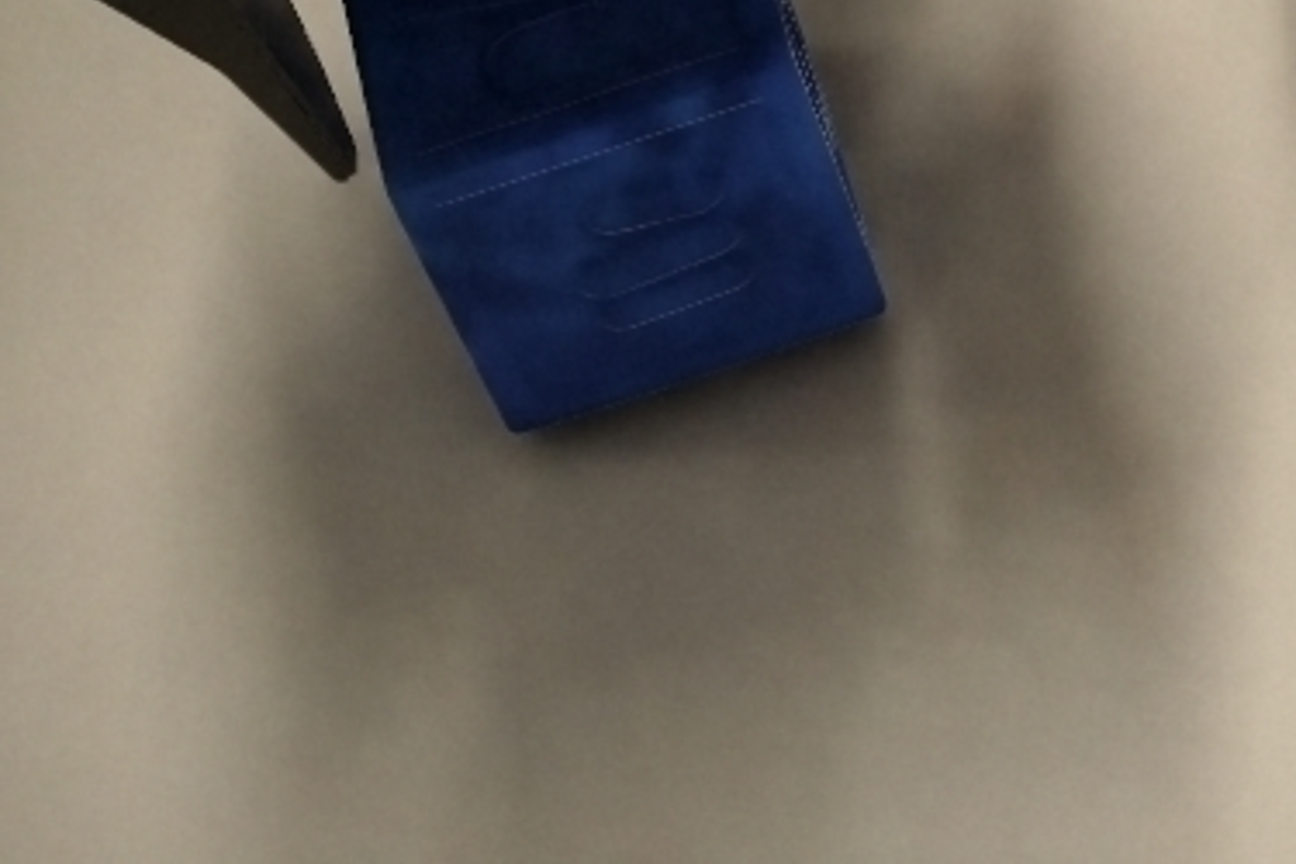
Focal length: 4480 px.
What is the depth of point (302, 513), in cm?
60.7
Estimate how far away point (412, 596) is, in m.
0.59
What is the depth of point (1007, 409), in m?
0.59
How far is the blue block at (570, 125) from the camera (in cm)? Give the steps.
Physical size ≈ 6.1 cm
Edges: (383, 188), (808, 47)
Apparent size = √((808 - 383)² + (188 - 47)²) = 448 px
Depth = focal length × physical size / apparent size = 4480 × 6.1 / 448 = 61.0 cm
